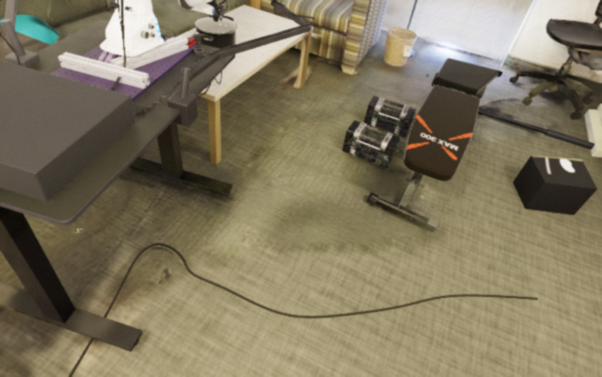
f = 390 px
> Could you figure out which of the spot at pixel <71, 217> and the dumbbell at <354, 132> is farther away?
The dumbbell at <354, 132>.
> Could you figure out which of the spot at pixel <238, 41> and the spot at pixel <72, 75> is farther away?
The spot at pixel <238, 41>.
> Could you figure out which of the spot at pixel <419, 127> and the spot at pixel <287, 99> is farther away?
The spot at pixel <287, 99>.
